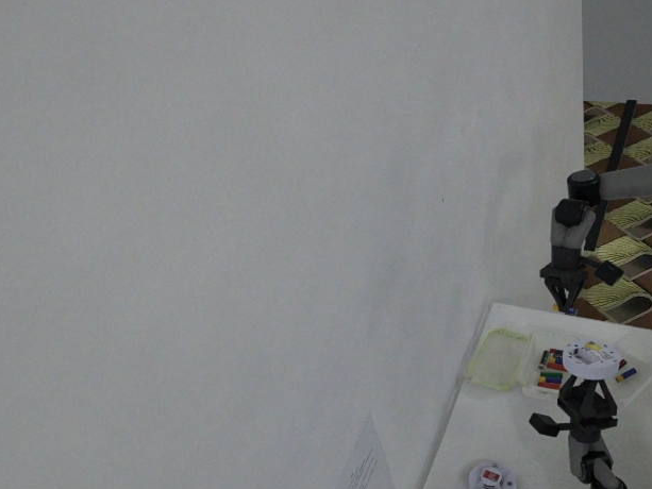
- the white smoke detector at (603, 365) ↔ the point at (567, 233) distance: 0.28m.
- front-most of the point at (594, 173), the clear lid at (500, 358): The point at (594, 173).
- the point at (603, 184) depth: 1.57m.
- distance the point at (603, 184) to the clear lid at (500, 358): 0.53m.
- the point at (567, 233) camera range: 1.56m.
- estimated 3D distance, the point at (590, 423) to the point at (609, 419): 0.04m.
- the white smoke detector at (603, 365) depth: 1.40m.
